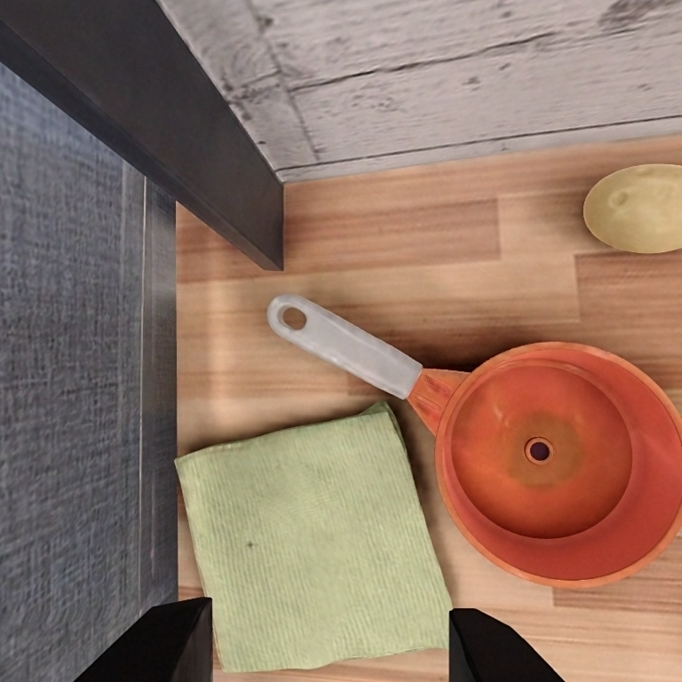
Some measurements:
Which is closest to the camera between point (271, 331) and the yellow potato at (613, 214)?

the yellow potato at (613, 214)

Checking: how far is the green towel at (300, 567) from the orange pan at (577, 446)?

12.8 cm

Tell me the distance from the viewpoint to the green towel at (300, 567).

17.4 cm

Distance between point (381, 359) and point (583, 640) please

14.2 cm

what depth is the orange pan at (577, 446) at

16.8 cm

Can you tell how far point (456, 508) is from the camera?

15.7 cm

